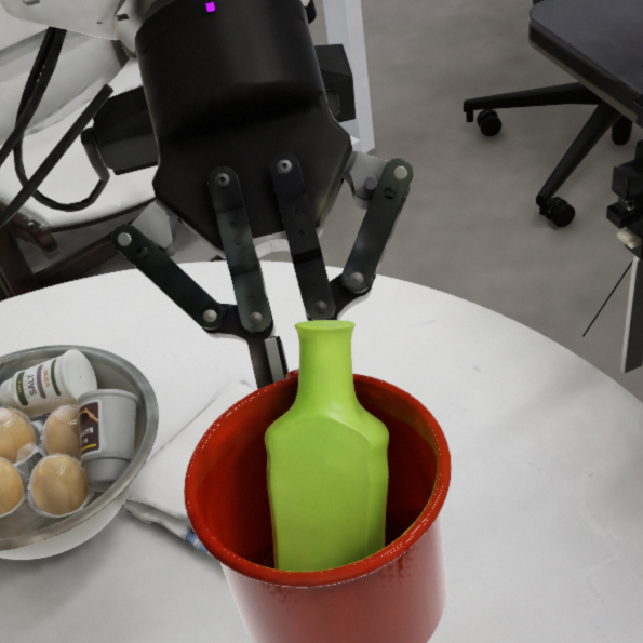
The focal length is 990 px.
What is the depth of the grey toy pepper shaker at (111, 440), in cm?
69.7
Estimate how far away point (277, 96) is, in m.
0.39
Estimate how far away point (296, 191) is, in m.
0.40
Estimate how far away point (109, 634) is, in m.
0.68
